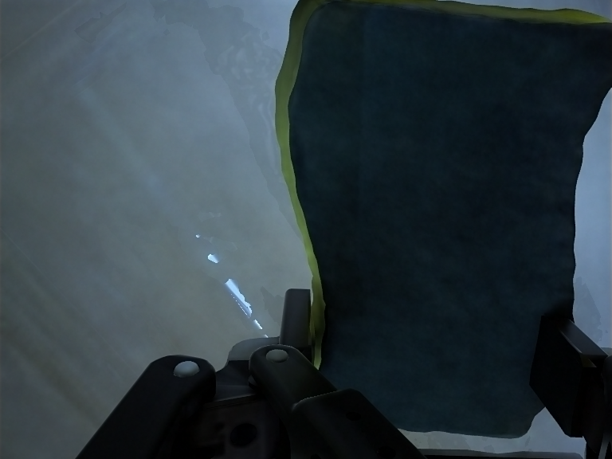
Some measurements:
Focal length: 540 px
(1) distance pixel (327,311) and pixel (302,369)
[cm]
Solution: 3.5cm.
(2) Pixel (310,61) vs pixel (327,311): is the first one nearer the camera?
Solution: Yes.
(3) How far is pixel (310,61) from pixel (23,1)? [cm]
Solution: 17.3cm.
(4) What's farther from the viewpoint: pixel (302,369) or pixel (385,217)?
Solution: Pixel (385,217).
(5) What's farther from the viewpoint: pixel (603,266) or pixel (418,417)?
Solution: Pixel (603,266).
(6) What depth would a depth sensor at the camera report for pixel (23,1)? [cm]
Solution: 22.5cm.
